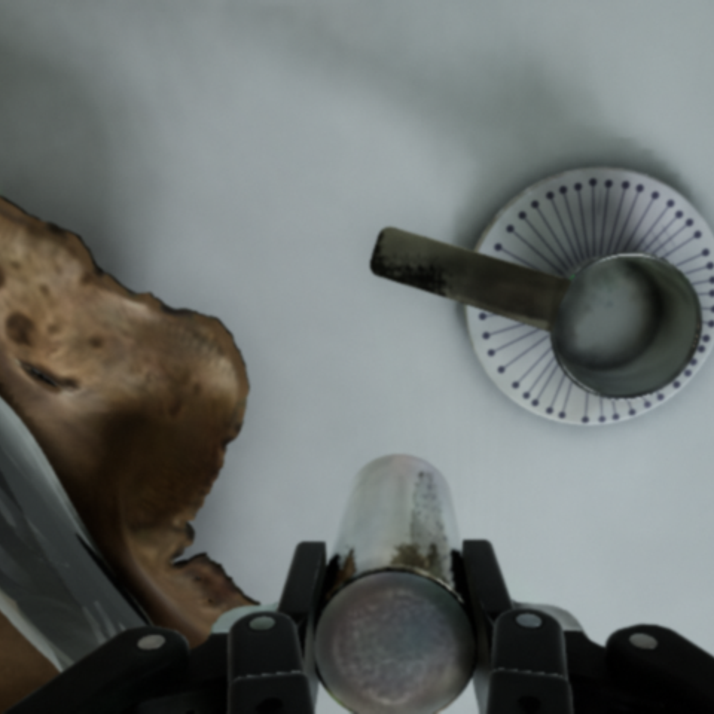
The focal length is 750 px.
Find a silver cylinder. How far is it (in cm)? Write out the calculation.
Pixel: (372, 625)
Endpoints: (323, 583), (468, 583)
Apparent size = 468 - 323 = 145 px
Real size ≈ 3.0 cm
Distance from the camera = focal length * real size / apparent size = 750 * 3.0 / 145 = 15.5 cm
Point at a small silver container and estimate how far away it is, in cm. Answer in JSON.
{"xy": [583, 313], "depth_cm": 29.9}
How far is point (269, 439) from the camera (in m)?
0.323
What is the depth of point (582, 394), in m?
0.307
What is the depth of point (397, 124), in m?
0.294
